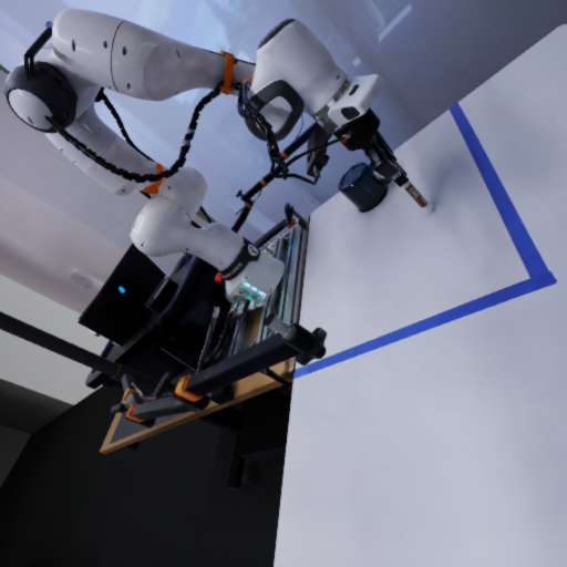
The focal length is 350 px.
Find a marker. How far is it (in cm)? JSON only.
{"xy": [423, 203], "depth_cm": 73.0}
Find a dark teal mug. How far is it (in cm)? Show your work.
Position in the image: (369, 185)
Opposite edges: (348, 168), (381, 201)
Size in pixels = √((381 - 348)² + (201 - 168)²) = 47 px
Physical size ≈ 12.8 cm
Depth = focal length · physical size / size in pixels = 350 · 12.8 / 47 = 95.3 cm
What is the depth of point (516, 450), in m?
0.41
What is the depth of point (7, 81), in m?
0.56
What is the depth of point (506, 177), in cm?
64.6
